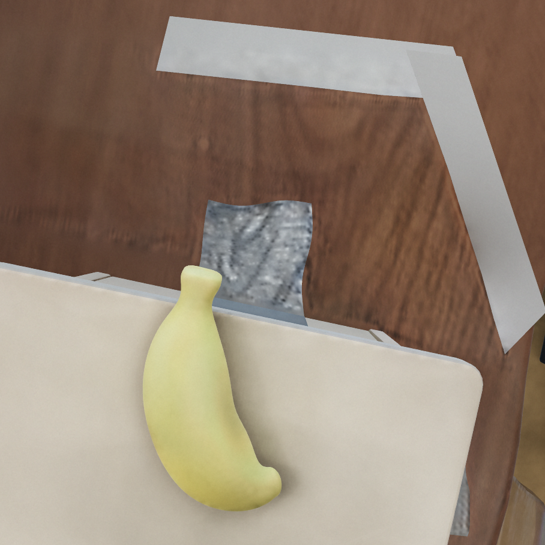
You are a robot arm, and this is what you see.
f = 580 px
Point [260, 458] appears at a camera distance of 16cm.
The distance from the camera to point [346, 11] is 25cm.
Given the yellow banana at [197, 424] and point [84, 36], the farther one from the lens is point [84, 36].
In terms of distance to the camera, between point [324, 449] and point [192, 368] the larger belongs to point [324, 449].
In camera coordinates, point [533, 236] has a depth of 26cm.
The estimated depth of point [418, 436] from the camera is 16cm.
